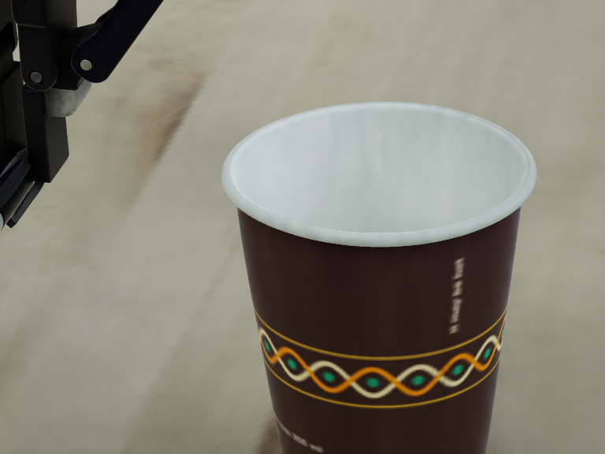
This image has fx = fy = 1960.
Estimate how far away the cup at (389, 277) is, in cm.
55.1
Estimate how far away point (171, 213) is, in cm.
77.4
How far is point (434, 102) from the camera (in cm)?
86.3
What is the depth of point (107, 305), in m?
0.710
